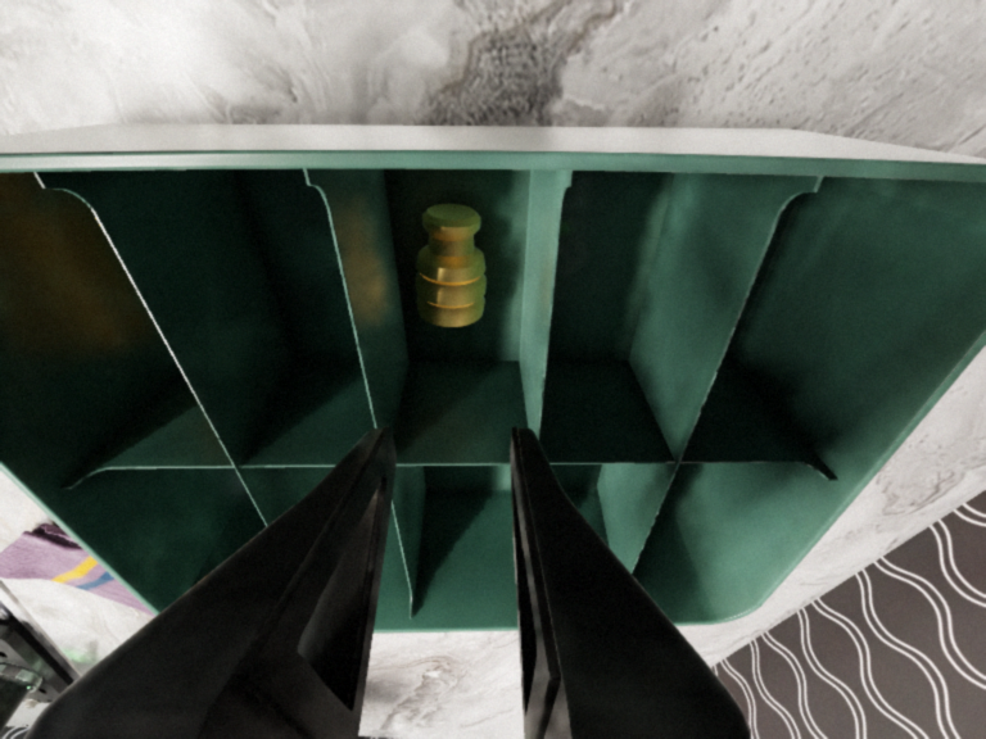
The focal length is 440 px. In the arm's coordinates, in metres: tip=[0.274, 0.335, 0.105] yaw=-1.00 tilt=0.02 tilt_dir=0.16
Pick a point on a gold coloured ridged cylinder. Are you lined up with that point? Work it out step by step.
Gold coloured ridged cylinder: at (448, 282)
Going straight down, the gripper lands at: (462, 322)
Gap right in the picture: about -0.004 m
Gap up in the picture: about 0.018 m
Picture right, in the arm's axes = (cos(yaw), sin(yaw)) = (cos(-1.00), sin(-1.00)) = (0.540, -0.841)
Picture up, in the arm's axes = (-sin(yaw), cos(yaw)) = (0.841, 0.540)
Move = gap right * picture right + gap up * picture up = -0.004 * (0.540, -0.841) + 0.018 * (0.841, 0.540) = (0.013, 0.013) m
New position = tip + move = (0.274, 0.335) + (0.013, 0.013) = (0.287, 0.348) m
Length of the move = sqrt(0.013^2 + 0.013^2) = 0.018 m
Lined up (within 0.02 m)? 0.018 < 0.02, so yes
